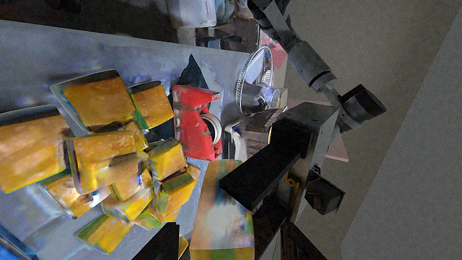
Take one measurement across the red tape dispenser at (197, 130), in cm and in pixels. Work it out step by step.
Actual span ≈ 19.3 cm
Edge pixels: (196, 87), (199, 159)
Span in pixels = sqrt((199 - 196)^2 + (159 - 87)^2) = 72 px
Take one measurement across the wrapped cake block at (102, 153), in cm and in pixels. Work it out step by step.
Actual span ≈ 7.9 cm
Edge pixels: (99, 133), (108, 185)
Span in pixels = sqrt((108 - 99)^2 + (185 - 133)^2) = 53 px
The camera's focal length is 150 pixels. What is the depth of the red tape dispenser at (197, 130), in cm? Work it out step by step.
Depth = focal length * actual span / span in pixels = 150 * 19.3 / 72 = 40.2 cm
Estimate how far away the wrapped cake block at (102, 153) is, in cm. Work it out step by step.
Depth = focal length * actual span / span in pixels = 150 * 7.9 / 53 = 22.4 cm
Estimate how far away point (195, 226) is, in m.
0.084
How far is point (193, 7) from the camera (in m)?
1.095
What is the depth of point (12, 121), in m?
0.163
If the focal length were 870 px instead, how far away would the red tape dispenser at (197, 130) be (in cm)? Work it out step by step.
Depth = focal length * actual span / span in pixels = 870 * 19.3 / 72 = 233.2 cm
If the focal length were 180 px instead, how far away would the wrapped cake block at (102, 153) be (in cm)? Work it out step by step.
Depth = focal length * actual span / span in pixels = 180 * 7.9 / 53 = 26.8 cm
